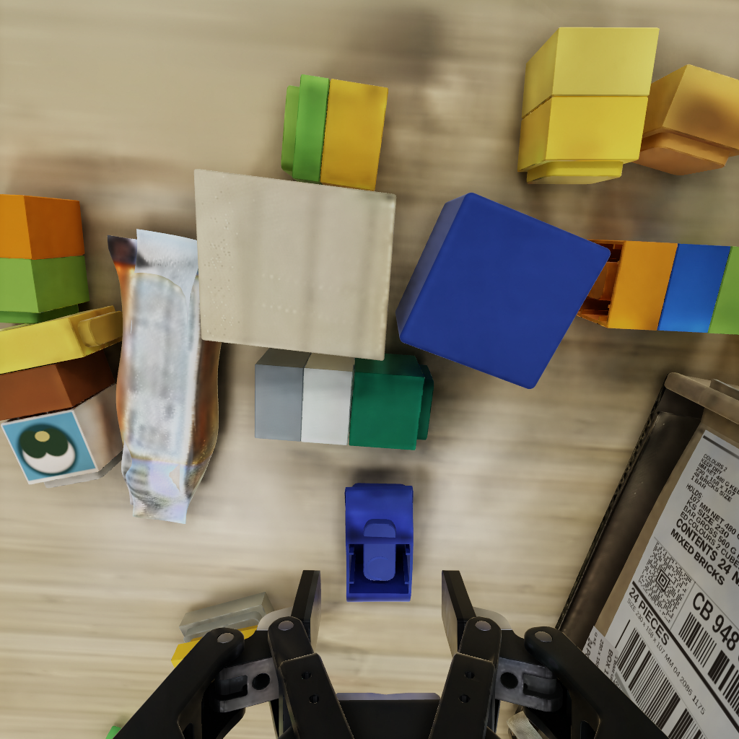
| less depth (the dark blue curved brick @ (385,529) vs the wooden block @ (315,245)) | wooden block |
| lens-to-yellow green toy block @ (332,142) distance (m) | 0.153 |
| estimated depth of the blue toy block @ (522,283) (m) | 0.147 |
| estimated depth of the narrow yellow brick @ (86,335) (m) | 0.175 |
